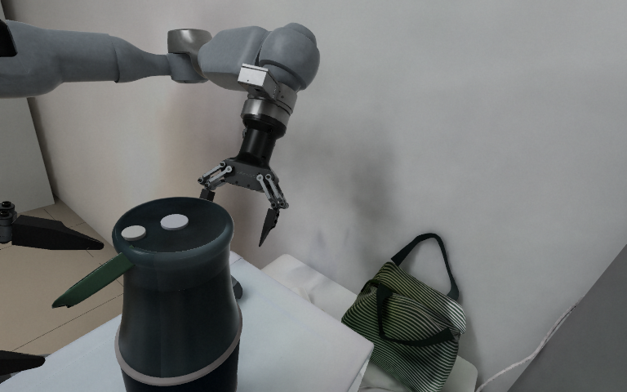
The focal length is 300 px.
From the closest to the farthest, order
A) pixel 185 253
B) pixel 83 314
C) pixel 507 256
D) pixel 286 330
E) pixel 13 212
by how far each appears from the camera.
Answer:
pixel 185 253 < pixel 13 212 < pixel 286 330 < pixel 507 256 < pixel 83 314

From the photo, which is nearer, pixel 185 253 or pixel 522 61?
pixel 185 253

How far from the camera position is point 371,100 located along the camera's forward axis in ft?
2.300

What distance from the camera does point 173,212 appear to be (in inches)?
8.52

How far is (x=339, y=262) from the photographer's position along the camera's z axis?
0.899m

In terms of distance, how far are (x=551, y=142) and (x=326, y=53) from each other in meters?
0.500

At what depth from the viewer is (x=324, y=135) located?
2.633 ft

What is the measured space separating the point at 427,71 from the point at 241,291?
0.549 metres

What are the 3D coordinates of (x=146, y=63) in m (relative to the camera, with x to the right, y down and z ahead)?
(-0.354, -0.281, 0.645)

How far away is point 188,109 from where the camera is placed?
43.27 inches

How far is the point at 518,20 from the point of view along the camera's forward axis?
0.515m

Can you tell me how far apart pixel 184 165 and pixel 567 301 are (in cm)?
123.3

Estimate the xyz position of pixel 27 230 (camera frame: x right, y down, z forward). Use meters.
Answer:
(-0.219, 0.027, 0.232)

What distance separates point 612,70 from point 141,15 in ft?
4.384

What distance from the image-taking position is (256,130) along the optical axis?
1.503 ft

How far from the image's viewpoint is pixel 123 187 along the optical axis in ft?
5.278

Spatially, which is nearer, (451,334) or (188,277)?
(188,277)
